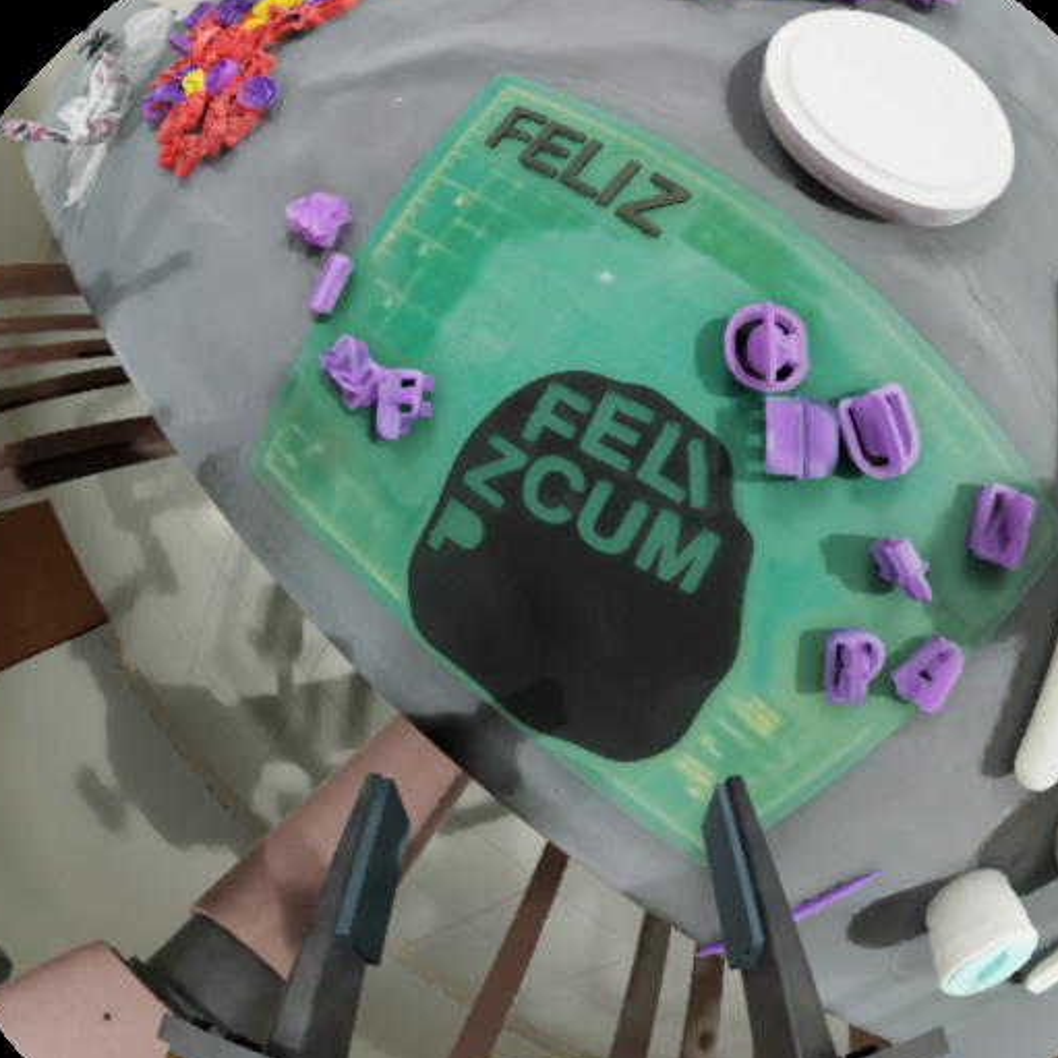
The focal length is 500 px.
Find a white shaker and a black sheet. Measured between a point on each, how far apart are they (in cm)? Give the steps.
White shaker: at (980, 905), depth ≈ 15.0 cm
Black sheet: at (566, 620), depth ≈ 19.0 cm
Gap across the image ≈ 25.4 cm
Depth gap = 19.0 - 15.0 = 4.0 cm
Straight-line distance = sqrt(gap across the image^2 + depth gap^2) = sqrt(25.4^2 + 4.0^2) = 25.7 cm
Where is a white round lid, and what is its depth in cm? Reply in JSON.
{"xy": [854, 114], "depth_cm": 9.9}
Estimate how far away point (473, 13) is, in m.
0.13
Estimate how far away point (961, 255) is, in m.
0.12
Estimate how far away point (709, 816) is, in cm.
11.4
